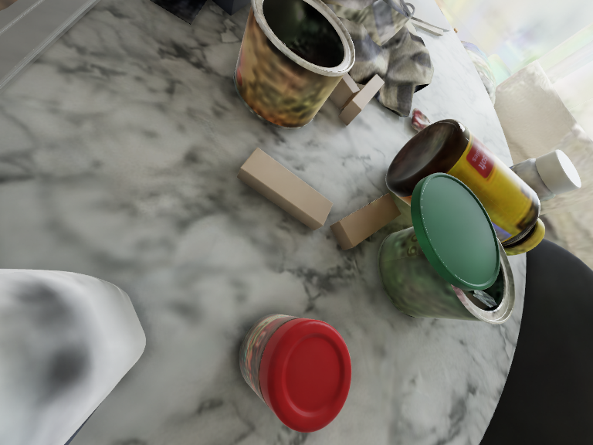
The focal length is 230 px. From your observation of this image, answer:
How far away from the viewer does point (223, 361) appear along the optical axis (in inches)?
5.31

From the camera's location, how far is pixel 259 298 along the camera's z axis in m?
0.155

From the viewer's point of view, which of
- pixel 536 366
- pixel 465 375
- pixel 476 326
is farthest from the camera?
pixel 536 366

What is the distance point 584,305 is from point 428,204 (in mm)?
337

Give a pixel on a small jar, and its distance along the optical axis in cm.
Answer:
(265,328), 12.5 cm

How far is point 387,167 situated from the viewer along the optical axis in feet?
0.858

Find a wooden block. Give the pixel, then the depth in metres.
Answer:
(364, 220), 0.199 metres

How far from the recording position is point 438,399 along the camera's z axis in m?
0.194

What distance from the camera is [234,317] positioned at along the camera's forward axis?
144 millimetres

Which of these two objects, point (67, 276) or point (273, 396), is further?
point (273, 396)

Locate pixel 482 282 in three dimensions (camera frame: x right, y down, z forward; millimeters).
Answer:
(127, 41, 154)

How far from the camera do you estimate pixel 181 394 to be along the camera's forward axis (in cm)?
12.2

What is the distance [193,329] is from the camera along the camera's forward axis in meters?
0.133

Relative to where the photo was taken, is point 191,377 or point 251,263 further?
point 251,263

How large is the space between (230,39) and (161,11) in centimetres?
5.7

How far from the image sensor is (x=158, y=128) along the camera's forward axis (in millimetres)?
160

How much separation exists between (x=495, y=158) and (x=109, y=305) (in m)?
0.281

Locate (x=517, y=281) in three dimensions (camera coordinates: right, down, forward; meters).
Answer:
(0.303, 0.081, 0.310)

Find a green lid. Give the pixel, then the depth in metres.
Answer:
(460, 232), 0.161 metres

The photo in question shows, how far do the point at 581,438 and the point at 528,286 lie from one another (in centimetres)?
17.4
